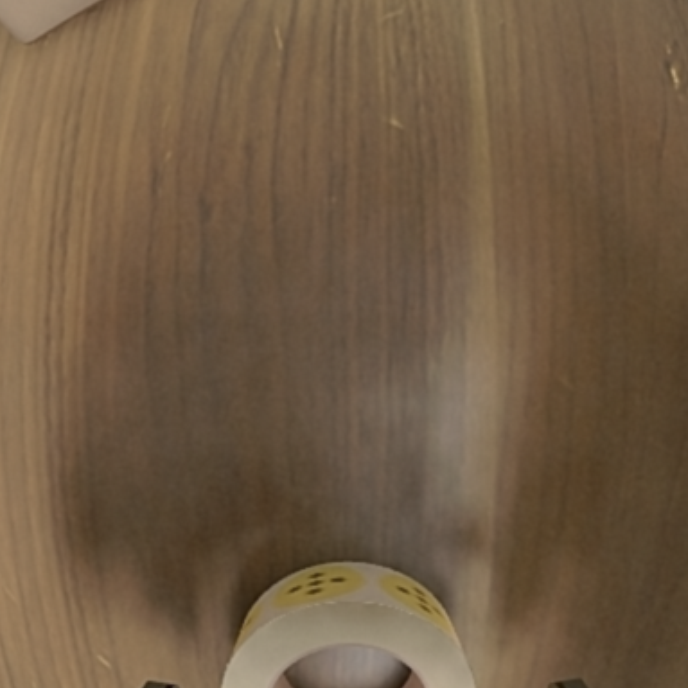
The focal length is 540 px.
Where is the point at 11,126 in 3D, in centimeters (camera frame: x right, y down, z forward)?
(-11.1, -7.2, 14.7)

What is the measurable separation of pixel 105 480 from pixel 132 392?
1.07 inches

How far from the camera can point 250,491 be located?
0.463 ft

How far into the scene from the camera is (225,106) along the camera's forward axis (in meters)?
0.147

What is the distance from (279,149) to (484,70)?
0.068 meters

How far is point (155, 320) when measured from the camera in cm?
14.3

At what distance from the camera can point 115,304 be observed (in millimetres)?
144

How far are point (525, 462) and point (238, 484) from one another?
7.9 cm

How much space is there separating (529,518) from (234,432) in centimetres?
8.5

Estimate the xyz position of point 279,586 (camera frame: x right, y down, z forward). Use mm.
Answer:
(-17, 65, 134)

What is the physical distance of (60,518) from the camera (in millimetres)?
140

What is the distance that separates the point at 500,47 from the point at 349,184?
0.225 ft

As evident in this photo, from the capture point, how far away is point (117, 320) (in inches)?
5.65

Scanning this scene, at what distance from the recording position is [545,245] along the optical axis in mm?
145

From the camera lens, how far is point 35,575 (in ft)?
0.456

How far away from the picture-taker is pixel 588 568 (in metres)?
0.140

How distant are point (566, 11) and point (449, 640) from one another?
0.194m

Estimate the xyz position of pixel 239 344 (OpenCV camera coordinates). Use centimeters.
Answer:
(-2.8, 0.0, 14.3)
